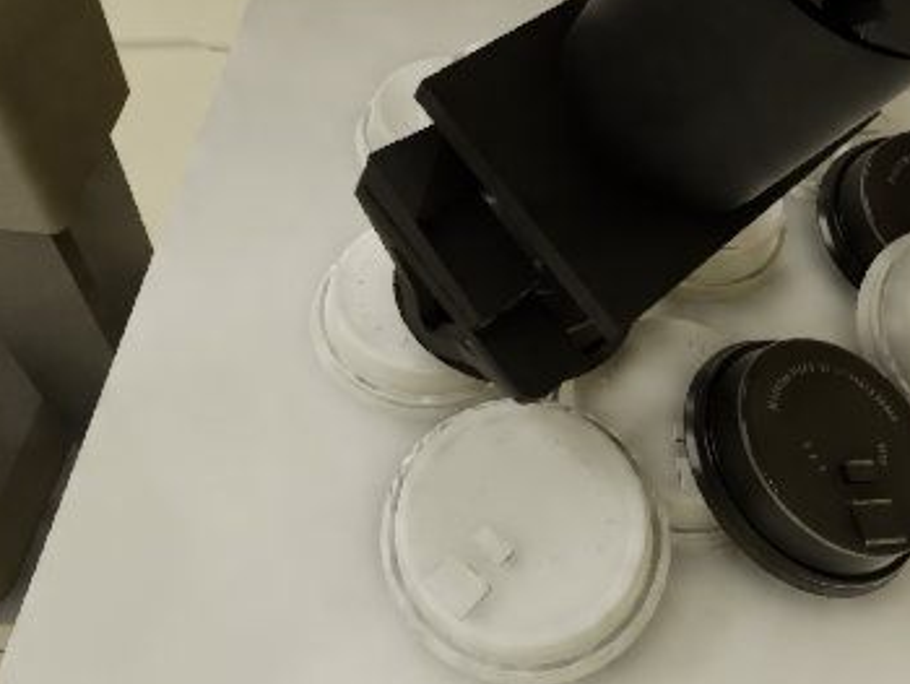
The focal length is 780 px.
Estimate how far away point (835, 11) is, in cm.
11.3
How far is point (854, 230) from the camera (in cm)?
29.3
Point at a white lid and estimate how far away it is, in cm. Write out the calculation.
Pixel: (557, 492)
Opposite edges: (380, 542), (670, 542)
Span in the image = 670 − 380 = 290 px
Physical span ≈ 8.3 cm
Depth = focal length × physical span ÷ span in the image = 780 × 8.3 ÷ 290 = 22.3 cm
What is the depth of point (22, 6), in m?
0.476
